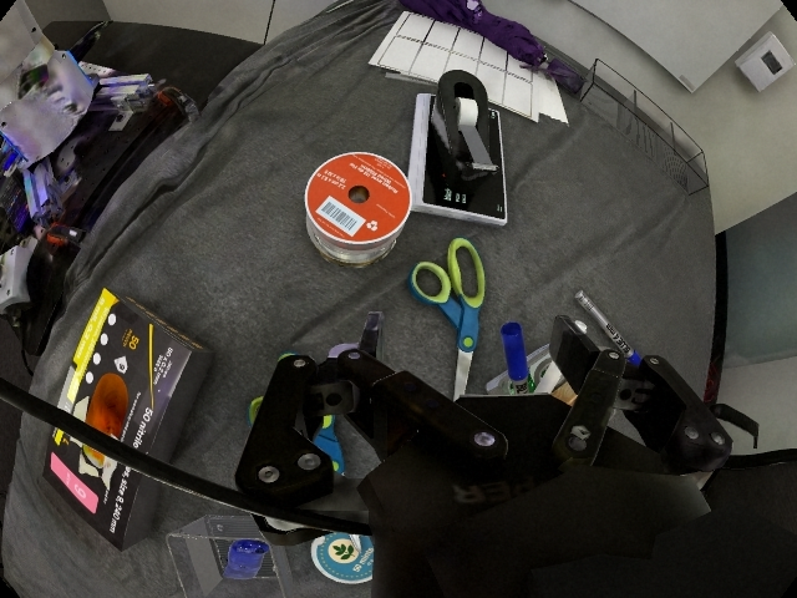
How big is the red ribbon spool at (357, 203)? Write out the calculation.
True size ≈ 9.8 cm
Edges: (305, 203), (412, 203)
Size in pixels = 412 − 305 = 107 px
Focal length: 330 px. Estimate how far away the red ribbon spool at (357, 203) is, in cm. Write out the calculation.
Distance = focal length × true size / size in pixels = 330 × 9.8 / 107 = 30.2 cm
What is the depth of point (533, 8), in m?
0.48
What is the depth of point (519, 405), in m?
0.09
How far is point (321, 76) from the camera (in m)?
0.41
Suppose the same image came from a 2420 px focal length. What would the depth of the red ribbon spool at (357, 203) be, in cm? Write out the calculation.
Distance = focal length × true size / size in pixels = 2420 × 9.8 / 107 = 221.6 cm
